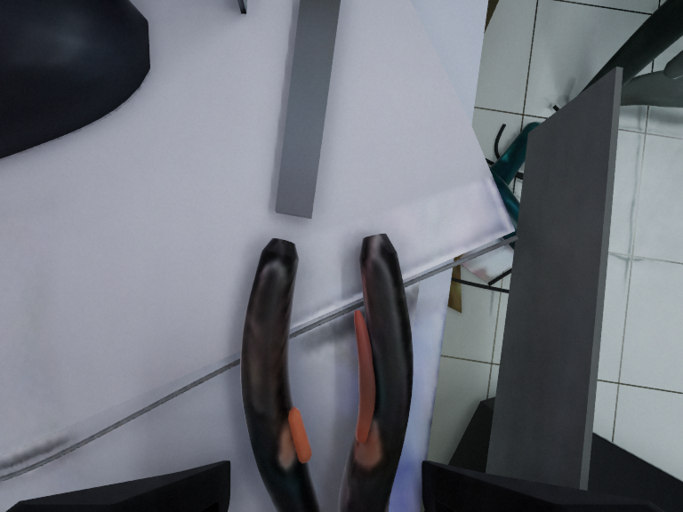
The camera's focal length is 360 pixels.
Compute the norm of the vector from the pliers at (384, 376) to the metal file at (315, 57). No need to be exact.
0.11 m.
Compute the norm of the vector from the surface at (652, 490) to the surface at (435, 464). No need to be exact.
0.78 m.
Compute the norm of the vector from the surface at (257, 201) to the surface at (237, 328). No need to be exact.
0.05 m.
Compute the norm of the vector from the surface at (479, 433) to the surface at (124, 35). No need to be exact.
0.87 m.
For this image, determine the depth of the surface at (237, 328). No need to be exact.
0.13 m.
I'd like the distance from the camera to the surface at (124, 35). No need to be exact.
0.12 m.
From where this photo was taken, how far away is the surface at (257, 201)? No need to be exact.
0.13 m.
